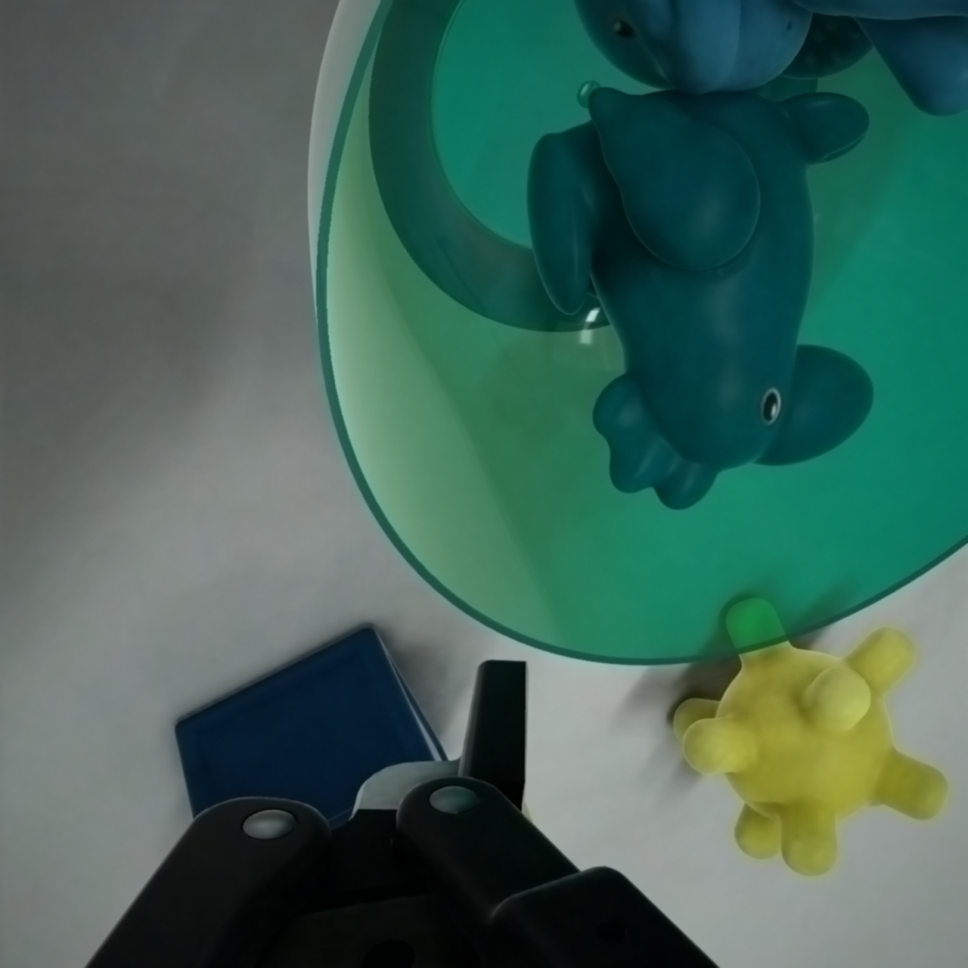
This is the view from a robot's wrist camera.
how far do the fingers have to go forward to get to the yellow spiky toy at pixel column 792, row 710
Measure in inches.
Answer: ~5 inches
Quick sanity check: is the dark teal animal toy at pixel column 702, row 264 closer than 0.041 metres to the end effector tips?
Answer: no
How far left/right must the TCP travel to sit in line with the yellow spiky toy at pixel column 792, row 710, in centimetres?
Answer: 4 centimetres right
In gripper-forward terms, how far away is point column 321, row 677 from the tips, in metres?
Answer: ~0.09 metres
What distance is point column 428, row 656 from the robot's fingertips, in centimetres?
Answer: ~14 centimetres
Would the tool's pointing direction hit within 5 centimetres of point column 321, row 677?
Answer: no
